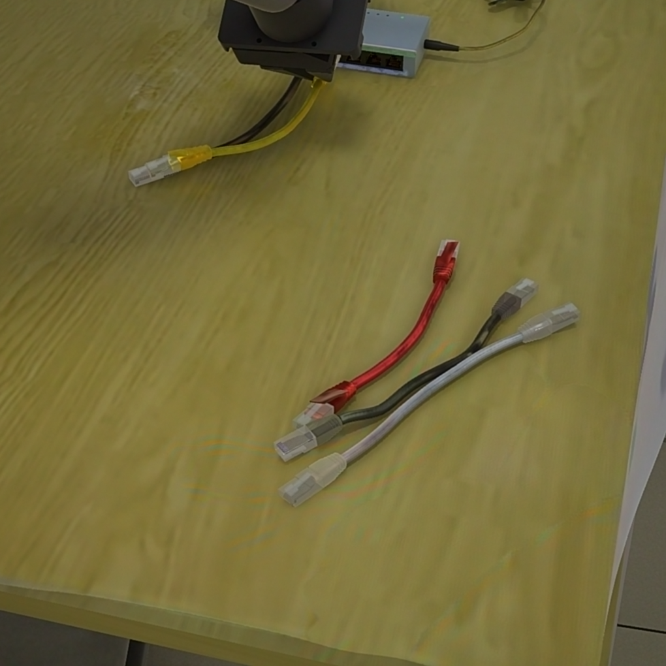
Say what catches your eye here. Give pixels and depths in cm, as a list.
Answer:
- light grey network cable [443,378]: 89.2 cm
- red network cable [438,284]: 95.9 cm

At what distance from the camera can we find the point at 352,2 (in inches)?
41.01

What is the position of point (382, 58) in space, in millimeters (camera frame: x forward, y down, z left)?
(1165, -214, -39)

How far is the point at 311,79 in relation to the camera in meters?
1.134

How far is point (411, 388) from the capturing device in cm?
88.6

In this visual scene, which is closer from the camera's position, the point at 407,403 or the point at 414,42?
the point at 407,403

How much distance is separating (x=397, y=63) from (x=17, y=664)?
0.674m

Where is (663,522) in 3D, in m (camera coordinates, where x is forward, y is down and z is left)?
(1.814, 0.230, -0.402)

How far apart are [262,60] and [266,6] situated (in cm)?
8.3

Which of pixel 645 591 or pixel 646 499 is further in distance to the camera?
pixel 646 499

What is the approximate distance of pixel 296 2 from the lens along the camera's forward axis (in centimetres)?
99.8

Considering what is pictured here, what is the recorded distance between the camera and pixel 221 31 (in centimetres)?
105.5

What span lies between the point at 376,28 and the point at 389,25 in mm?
11

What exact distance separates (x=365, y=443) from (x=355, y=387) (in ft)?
0.148

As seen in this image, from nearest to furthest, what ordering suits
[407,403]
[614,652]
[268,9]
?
[407,403]
[268,9]
[614,652]

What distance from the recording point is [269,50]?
3.448 ft

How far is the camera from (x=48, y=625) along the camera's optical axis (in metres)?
1.427

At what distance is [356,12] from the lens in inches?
40.89
